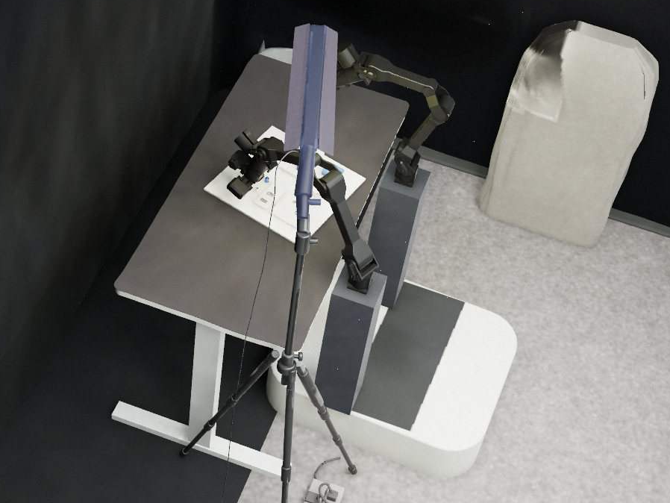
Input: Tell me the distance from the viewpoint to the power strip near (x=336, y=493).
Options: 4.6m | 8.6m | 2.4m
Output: 4.6m
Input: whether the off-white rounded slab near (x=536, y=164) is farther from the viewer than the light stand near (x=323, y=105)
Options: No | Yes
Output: Yes
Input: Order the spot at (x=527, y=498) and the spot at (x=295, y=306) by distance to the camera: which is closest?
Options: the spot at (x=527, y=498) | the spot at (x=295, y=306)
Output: the spot at (x=295, y=306)
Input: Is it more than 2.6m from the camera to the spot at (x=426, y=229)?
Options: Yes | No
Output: Yes
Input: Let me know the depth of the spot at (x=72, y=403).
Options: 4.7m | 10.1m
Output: 4.7m
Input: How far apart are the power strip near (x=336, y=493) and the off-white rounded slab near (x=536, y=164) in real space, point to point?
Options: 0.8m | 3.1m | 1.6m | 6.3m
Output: 1.6m
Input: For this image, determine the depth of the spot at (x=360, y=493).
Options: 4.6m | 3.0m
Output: 4.6m
